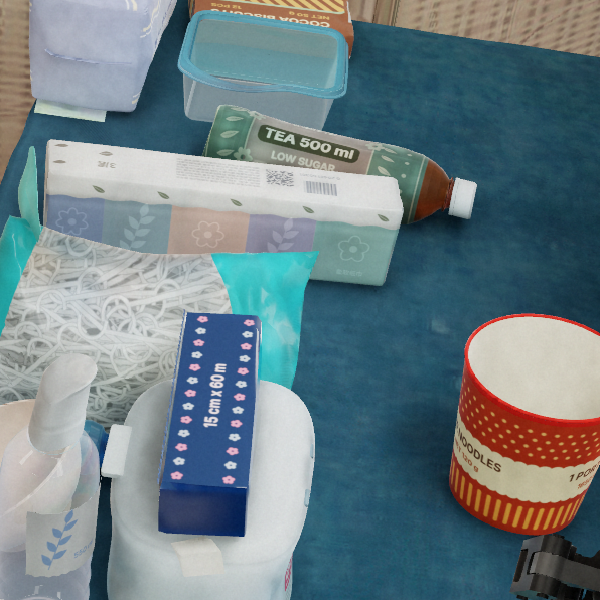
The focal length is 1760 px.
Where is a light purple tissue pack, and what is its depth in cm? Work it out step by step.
Pixel: (88, 23)
Edges: (29, 28), (166, 28)
Size in the image = 166 - 29 = 137 px
Physical size ≈ 12.4 cm
Distance from the camera = focal length · physical size / size in the image = 1760 · 12.4 / 137 = 159.3 cm
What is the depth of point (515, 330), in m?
1.18
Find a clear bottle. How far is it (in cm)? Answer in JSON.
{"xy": [30, 521], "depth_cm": 96.6}
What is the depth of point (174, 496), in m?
0.95
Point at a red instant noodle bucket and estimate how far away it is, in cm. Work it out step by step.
Pixel: (530, 366)
Edges: (516, 533), (543, 315)
Size in the image = √((543 - 516)² + (533 - 315)²) = 220 px
Physical size ≈ 14.6 cm
Distance from the camera = focal length · physical size / size in the image = 1760 · 14.6 / 220 = 116.8 cm
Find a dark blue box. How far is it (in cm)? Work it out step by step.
Pixel: (226, 375)
Edges: (167, 420), (255, 428)
Size in the image = √((255 - 167)² + (428 - 420)²) = 88 px
Physical size ≈ 5.0 cm
Distance from the camera = focal length · physical size / size in the image = 1760 · 5.0 / 88 = 100.0 cm
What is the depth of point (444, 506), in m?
1.18
